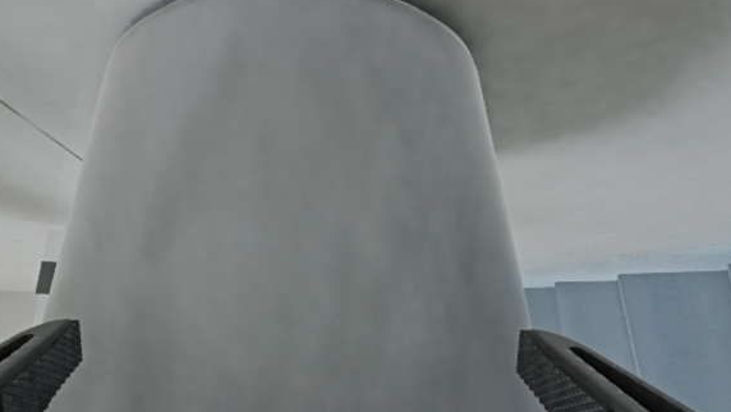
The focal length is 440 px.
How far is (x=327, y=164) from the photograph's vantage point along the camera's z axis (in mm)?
125

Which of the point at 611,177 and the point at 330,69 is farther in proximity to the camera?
the point at 611,177

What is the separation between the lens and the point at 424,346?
12.2cm

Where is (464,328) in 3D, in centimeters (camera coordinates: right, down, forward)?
(2.4, 3.2, 13.2)

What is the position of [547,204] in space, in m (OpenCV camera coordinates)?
(0.176, -0.007, 0.502)

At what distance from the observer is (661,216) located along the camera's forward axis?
0.575 meters

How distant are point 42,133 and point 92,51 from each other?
13.0 cm

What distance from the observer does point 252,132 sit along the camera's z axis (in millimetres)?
123

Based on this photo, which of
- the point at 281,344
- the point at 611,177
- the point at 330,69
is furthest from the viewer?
the point at 611,177

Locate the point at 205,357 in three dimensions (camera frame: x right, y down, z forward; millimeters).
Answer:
(-40, 36, 106)

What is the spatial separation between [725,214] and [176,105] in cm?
61.6

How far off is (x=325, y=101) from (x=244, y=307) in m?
0.063

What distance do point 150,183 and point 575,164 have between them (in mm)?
333

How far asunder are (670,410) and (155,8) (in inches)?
7.10

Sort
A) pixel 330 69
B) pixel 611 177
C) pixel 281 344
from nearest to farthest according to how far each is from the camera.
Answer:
pixel 281 344 → pixel 330 69 → pixel 611 177

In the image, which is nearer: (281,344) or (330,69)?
(281,344)

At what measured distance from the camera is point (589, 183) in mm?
428

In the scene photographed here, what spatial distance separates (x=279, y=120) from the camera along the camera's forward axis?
0.125m

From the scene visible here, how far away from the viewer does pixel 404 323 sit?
0.396 ft

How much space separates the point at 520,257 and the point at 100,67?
0.886 meters

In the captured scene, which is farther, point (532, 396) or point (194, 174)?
point (532, 396)

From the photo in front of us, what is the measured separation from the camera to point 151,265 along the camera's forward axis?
0.374ft

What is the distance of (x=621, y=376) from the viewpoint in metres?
0.087
